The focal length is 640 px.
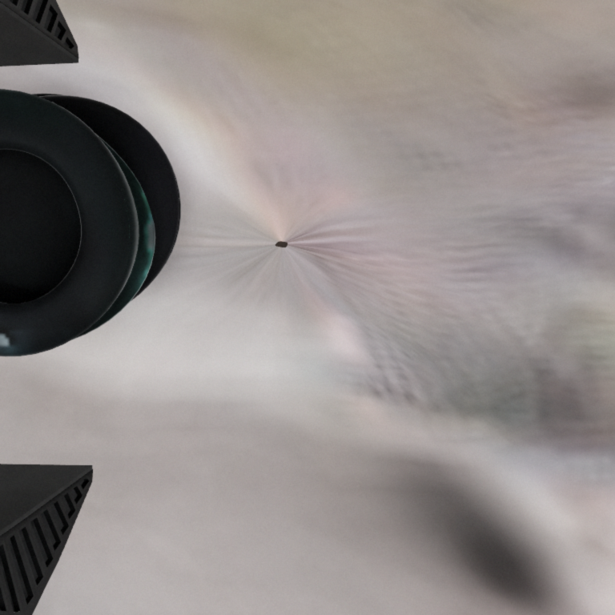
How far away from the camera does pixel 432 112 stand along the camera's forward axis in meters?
0.33

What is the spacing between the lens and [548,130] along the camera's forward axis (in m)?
0.32

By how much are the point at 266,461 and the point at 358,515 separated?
5.3 centimetres

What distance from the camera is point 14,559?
5.57 inches

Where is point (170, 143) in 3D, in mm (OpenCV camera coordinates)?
(-64, -76, 299)

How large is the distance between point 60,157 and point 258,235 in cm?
11.4

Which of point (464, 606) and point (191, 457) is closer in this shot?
point (464, 606)

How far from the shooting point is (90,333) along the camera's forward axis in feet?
1.04

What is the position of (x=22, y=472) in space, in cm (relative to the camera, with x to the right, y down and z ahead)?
(-7.6, 4.4, 17.2)

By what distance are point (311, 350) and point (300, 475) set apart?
69mm

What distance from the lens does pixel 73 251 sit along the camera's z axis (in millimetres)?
252

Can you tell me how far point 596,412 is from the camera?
37.8cm

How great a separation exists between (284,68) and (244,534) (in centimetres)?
21.4

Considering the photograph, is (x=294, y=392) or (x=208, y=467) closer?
(x=208, y=467)

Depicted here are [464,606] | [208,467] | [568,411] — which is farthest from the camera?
[568,411]

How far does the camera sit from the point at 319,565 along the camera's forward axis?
28.5 centimetres

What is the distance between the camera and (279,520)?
302mm

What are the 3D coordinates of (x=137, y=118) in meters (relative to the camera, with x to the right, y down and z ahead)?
(-0.077, -0.085, 0.292)

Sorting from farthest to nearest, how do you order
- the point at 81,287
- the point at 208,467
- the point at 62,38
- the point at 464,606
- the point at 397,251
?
the point at 397,251 > the point at 208,467 > the point at 464,606 > the point at 81,287 > the point at 62,38

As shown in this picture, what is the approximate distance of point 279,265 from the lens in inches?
13.11

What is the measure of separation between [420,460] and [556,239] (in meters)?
0.15

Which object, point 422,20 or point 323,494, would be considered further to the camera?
point 323,494

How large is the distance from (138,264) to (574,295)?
254mm
